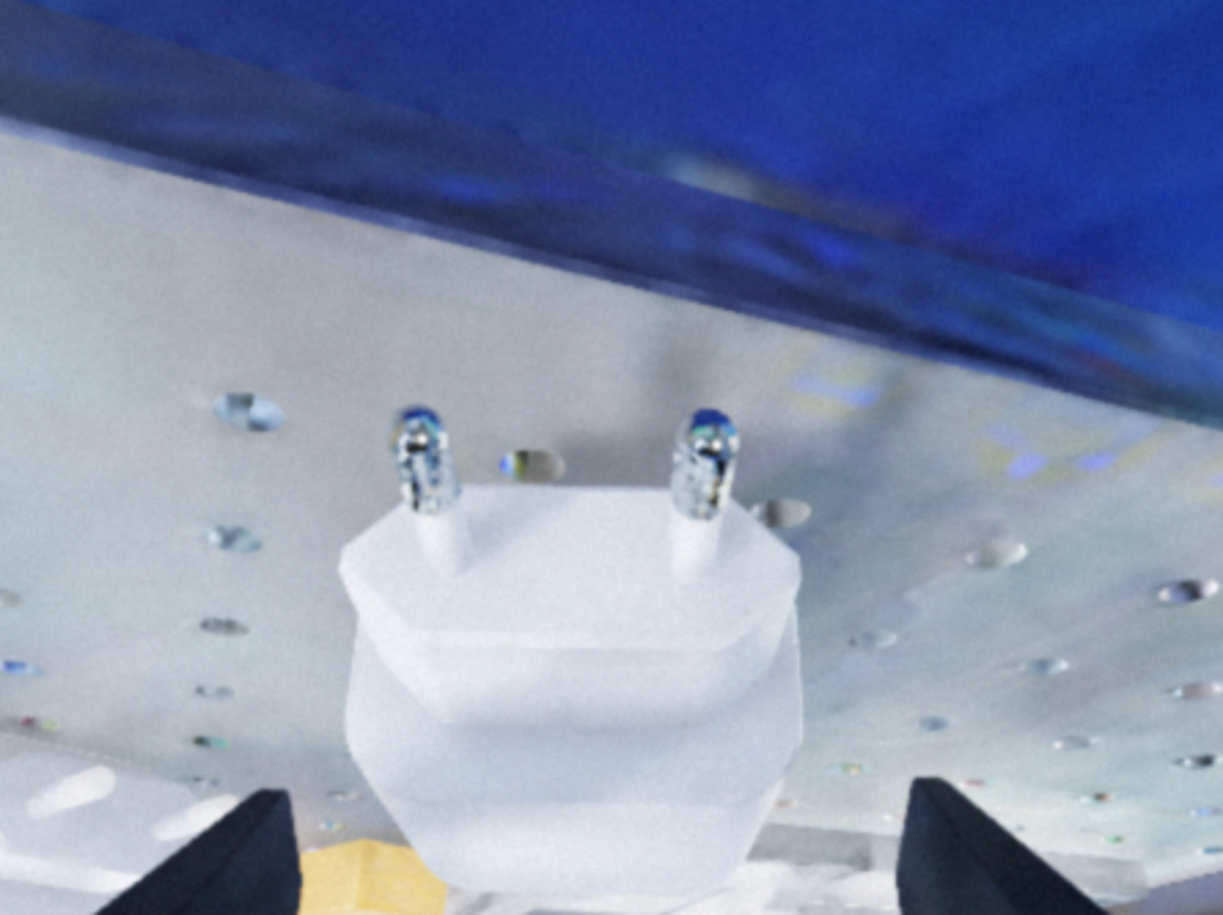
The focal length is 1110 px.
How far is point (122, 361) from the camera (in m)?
0.088
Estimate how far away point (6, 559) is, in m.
0.120
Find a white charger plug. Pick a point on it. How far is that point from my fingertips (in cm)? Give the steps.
Where the fingertips would meet: at (599, 829), depth: about 11.2 cm
White charger plug: at (553, 691), depth: about 9.0 cm
Forward = object depth - fingertip depth = 9.0 - 11.2 = -2.2 cm
Right of the fingertips: about -0.3 cm
Down from the fingertips: about -1.8 cm
Total distance = sqrt(forward^2 + right^2 + down^2) = sqrt((-2.2)^2 + (-0.3)^2 + (-1.8)^2) = 2.9 cm
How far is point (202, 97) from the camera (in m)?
0.074
